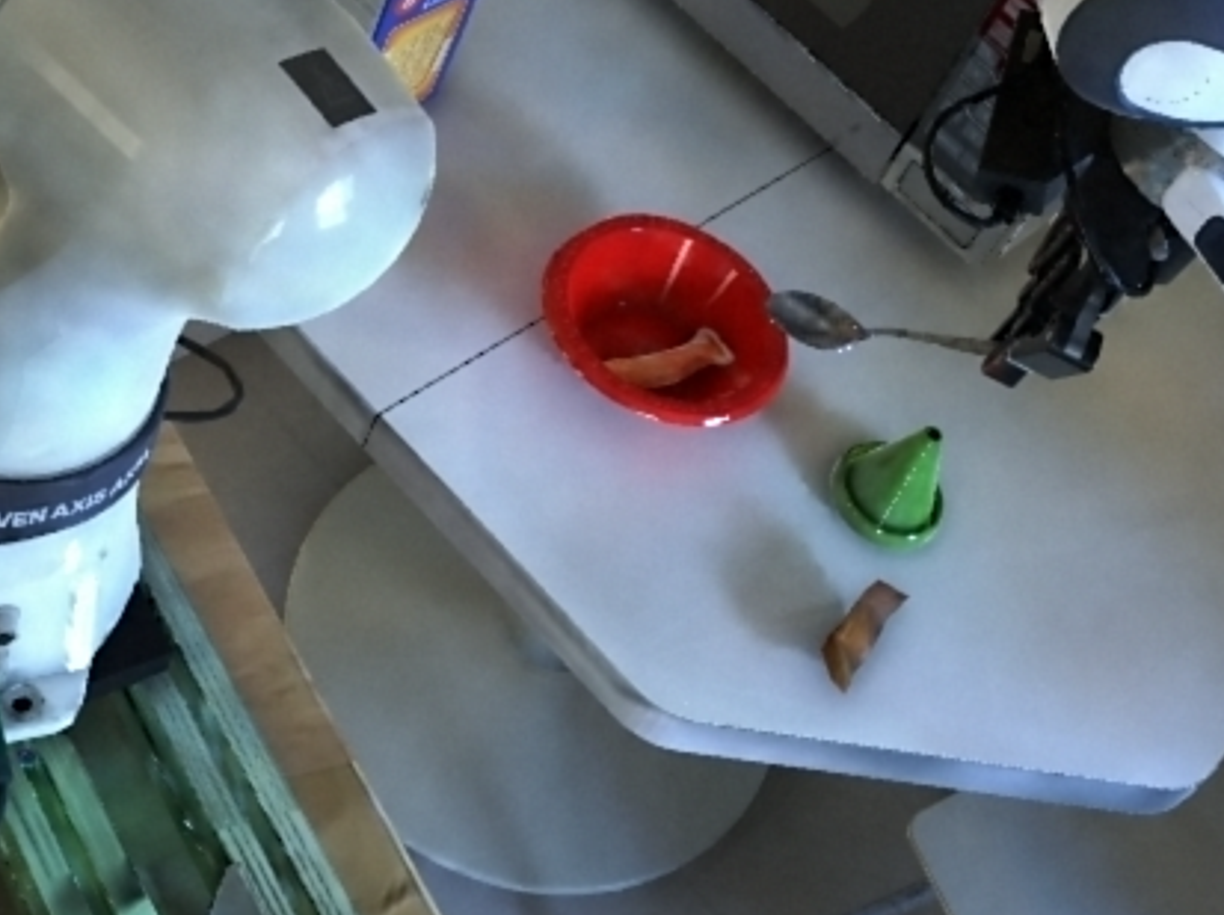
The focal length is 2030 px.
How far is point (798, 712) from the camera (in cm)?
107.5
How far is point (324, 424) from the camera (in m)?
1.955
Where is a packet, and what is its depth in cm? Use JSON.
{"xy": [706, 353], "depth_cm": 119.5}
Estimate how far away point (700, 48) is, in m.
1.408
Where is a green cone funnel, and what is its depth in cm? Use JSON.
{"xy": [893, 475], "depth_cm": 115.9}
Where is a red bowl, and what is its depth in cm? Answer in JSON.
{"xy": [600, 312], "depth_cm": 120.4}
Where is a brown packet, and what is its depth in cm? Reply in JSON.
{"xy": [852, 632], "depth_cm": 109.4}
